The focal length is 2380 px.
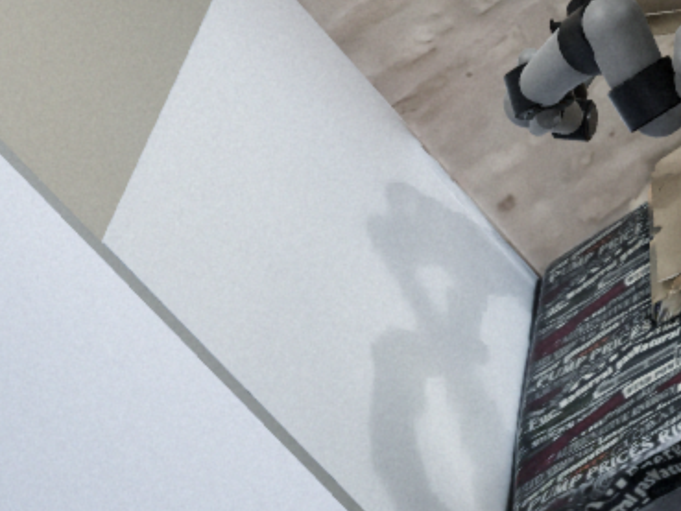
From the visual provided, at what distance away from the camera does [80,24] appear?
11.301 ft

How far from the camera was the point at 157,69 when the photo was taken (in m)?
3.56

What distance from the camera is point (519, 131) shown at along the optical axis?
412.0 cm

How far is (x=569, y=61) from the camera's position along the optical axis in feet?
10.21

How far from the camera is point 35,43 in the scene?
3.32m

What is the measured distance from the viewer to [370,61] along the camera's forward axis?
161.21 inches

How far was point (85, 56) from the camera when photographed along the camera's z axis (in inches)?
134.27

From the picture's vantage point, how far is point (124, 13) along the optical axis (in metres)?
3.56

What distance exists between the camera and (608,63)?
3.06 m
